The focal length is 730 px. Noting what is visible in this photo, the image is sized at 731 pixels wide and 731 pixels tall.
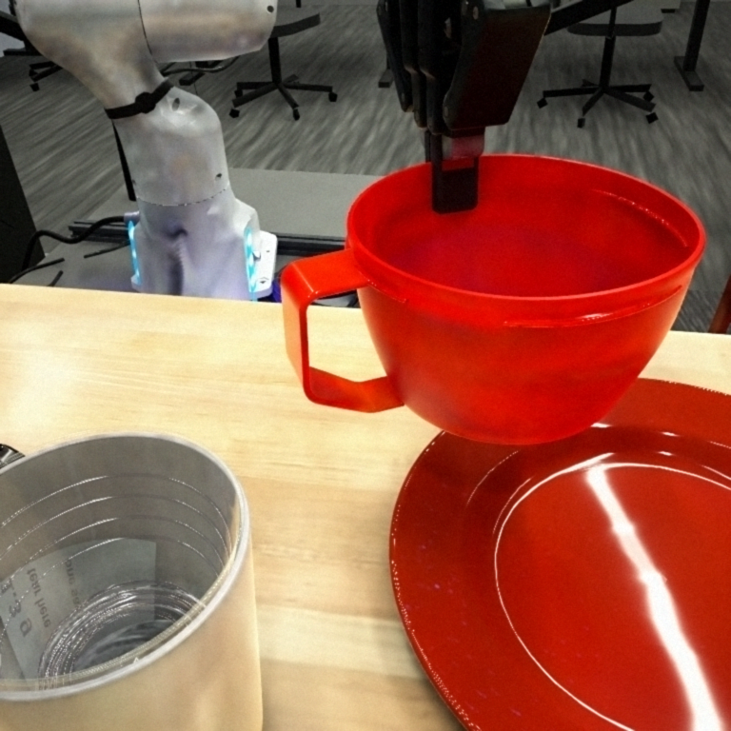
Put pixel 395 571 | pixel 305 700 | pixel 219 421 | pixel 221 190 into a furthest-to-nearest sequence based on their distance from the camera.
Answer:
pixel 221 190 > pixel 219 421 > pixel 395 571 > pixel 305 700

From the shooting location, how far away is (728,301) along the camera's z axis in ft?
5.11

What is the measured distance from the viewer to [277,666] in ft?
1.01

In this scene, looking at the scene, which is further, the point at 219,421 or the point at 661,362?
the point at 661,362

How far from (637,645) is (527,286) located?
0.566 ft

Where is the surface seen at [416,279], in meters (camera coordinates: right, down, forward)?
(0.017, -0.029, 0.249)

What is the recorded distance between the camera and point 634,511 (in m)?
0.37

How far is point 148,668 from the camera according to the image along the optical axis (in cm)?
18.5

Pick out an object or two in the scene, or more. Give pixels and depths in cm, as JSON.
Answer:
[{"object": "red measuring bowl", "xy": [484, 306], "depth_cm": 24.0}]

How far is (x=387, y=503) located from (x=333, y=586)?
5.8 cm

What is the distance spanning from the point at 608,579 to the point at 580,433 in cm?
9.2

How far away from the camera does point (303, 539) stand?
365 mm

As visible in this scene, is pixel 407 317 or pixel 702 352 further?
pixel 702 352

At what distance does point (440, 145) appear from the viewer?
0.33m

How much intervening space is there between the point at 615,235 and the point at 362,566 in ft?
0.64

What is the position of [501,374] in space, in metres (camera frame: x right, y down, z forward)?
(0.048, 0.003, 0.258)

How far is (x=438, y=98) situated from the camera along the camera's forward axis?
0.31 meters

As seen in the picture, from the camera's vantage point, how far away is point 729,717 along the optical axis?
28.6cm
